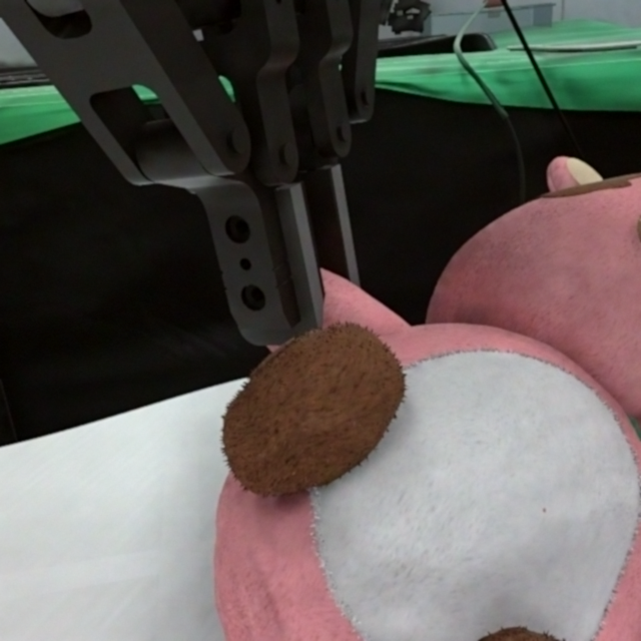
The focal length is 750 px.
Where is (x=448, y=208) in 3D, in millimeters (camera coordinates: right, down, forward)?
(115, -100, 670)

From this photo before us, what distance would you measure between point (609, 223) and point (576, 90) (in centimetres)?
52.8

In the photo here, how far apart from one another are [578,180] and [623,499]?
0.375 ft

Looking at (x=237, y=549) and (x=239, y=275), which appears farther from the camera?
(x=239, y=275)

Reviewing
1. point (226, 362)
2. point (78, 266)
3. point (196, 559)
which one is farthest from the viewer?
point (226, 362)

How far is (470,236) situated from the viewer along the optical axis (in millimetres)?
683

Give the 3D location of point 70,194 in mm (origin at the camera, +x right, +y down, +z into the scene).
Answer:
(-211, -106, 628)

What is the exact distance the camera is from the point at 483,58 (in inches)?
29.44

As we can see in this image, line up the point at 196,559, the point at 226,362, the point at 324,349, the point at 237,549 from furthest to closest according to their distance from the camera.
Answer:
the point at 226,362 → the point at 196,559 → the point at 237,549 → the point at 324,349

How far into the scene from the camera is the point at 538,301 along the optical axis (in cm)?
16.5

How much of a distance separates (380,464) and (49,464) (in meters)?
0.200

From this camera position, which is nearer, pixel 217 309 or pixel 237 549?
pixel 237 549

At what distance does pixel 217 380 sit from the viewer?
0.703m

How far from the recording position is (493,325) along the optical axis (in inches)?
6.86

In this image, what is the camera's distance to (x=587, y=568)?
13.2 cm

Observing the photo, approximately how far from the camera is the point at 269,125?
0.500ft

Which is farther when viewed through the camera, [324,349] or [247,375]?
[247,375]

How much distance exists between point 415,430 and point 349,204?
1.798 ft

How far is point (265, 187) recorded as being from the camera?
0.526 ft

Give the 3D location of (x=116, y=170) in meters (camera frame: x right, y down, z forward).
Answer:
(-0.171, -0.126, 0.626)

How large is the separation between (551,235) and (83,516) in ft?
0.582

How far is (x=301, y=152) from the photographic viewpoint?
18.1cm

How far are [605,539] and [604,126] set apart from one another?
1.960 ft
